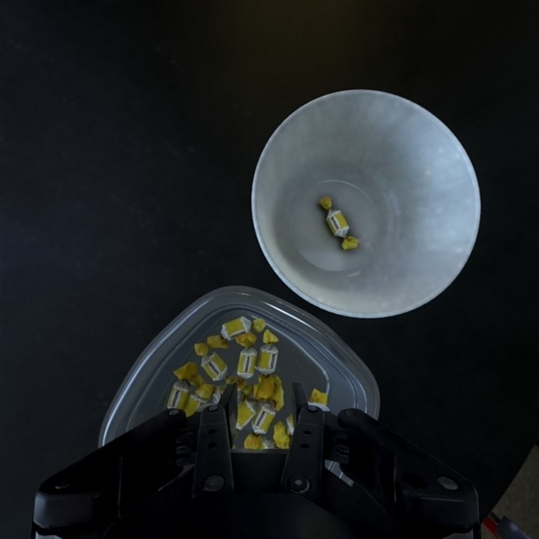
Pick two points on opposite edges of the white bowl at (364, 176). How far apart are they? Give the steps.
Physical size ≈ 16.2 cm
Opposite edges: (251, 203), (480, 203)
Size in pixels = 480 - 251 = 229 px
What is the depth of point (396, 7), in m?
0.271
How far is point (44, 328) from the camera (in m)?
0.216
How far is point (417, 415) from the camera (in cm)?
23.1
